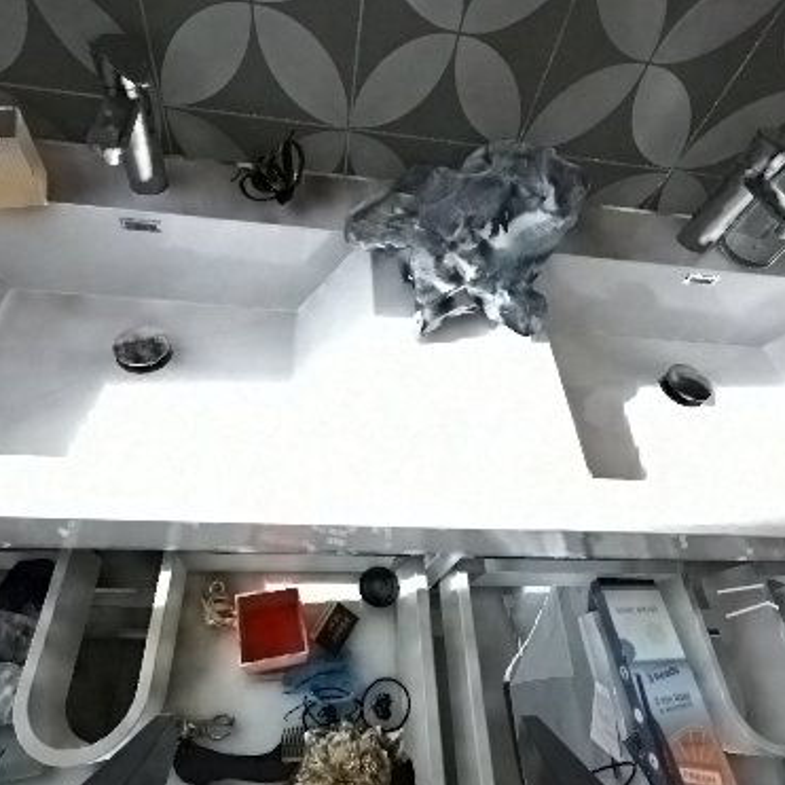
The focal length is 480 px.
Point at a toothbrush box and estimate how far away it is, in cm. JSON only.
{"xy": [673, 743], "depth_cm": 51.5}
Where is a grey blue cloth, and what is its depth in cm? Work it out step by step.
Pixel: (500, 242)
Endpoints: (349, 243), (562, 235)
Apparent size = sqrt((562 - 349)**2 + (243 - 235)**2) = 213 px
Real size ~ 23.4 cm
Depth = focal length * real size / apparent size = 480 * 23.4 / 213 = 52.7 cm
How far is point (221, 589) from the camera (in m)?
0.584
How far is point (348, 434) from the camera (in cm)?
47.7
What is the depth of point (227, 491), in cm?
39.3
